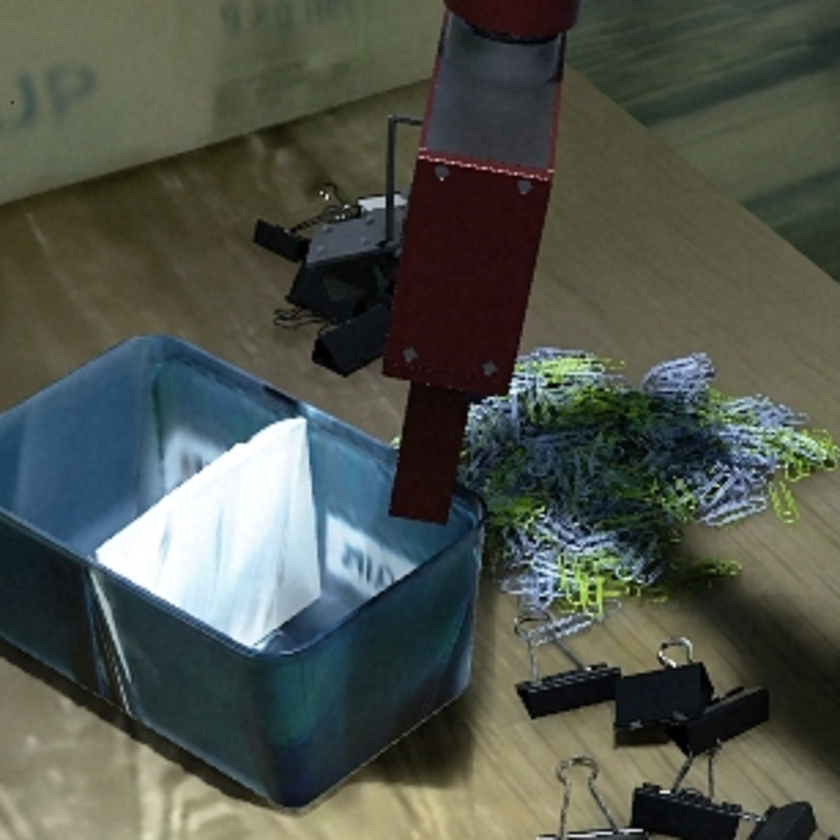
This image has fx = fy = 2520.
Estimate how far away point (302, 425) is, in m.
1.068
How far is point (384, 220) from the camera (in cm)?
90.6
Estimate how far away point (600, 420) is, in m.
1.186
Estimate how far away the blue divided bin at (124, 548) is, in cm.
106.0
